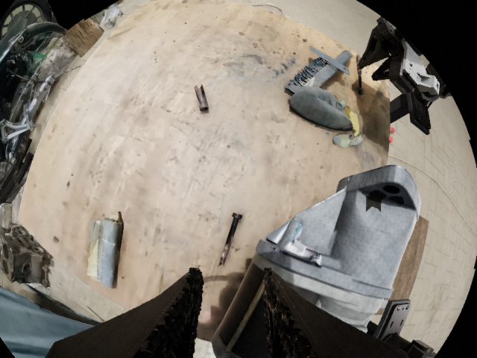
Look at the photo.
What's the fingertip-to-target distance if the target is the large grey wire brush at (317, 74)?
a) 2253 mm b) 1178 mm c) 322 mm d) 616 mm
c) 322 mm
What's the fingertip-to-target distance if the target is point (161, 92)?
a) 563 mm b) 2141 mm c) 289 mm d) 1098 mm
c) 289 mm
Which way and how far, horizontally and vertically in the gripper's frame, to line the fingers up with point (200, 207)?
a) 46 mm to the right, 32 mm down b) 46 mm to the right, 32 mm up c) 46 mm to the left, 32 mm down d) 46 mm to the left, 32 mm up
c) 46 mm to the left, 32 mm down
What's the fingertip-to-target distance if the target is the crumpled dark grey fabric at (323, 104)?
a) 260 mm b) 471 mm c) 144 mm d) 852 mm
a) 260 mm
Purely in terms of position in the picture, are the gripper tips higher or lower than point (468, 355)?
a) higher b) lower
a) higher
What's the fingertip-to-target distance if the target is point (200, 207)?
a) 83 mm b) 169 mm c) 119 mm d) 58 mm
b) 169 mm
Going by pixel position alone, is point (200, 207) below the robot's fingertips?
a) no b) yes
a) no
